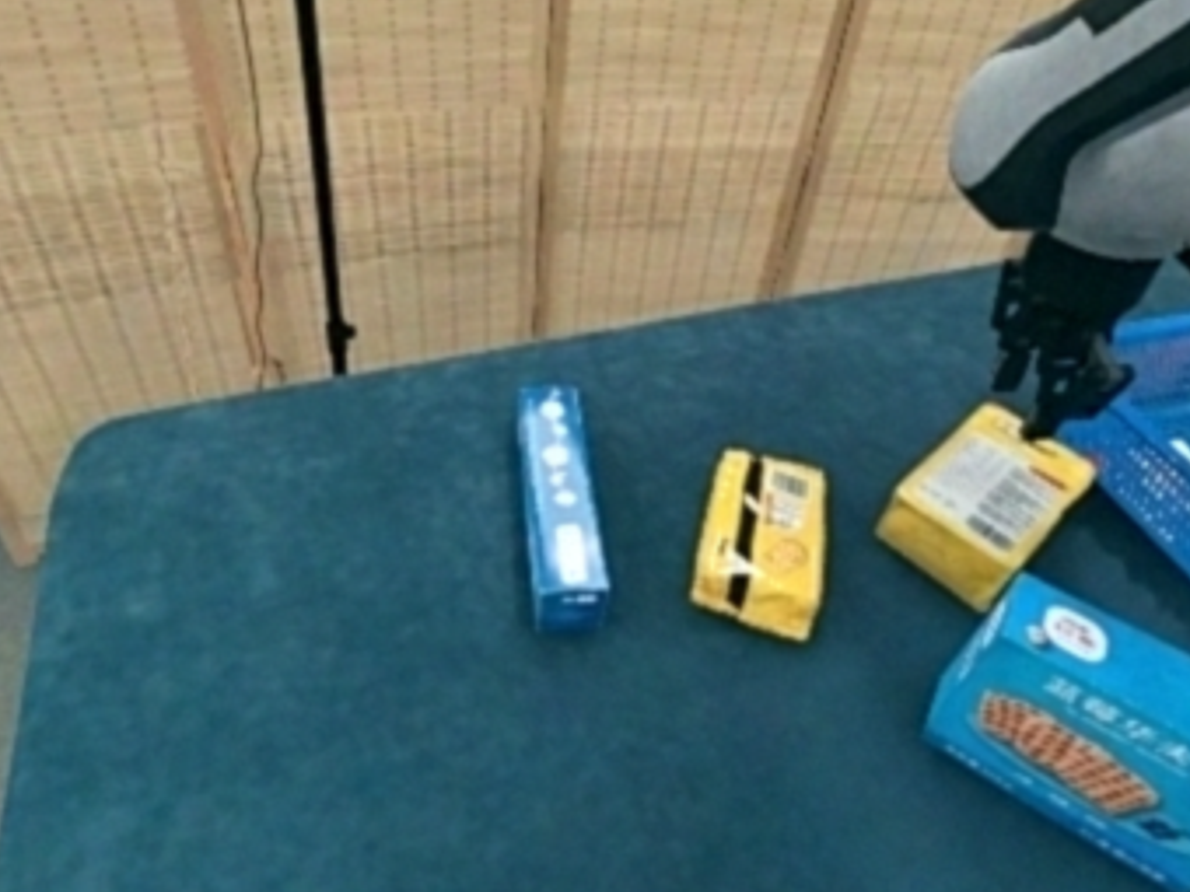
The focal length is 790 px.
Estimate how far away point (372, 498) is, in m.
0.674
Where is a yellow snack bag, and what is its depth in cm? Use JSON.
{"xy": [740, 533], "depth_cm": 61.0}
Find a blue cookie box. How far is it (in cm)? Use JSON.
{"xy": [1188, 750], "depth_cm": 42.6}
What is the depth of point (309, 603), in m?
0.594
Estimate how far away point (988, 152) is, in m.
0.373
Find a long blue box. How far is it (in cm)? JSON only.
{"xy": [554, 550], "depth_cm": 58.3}
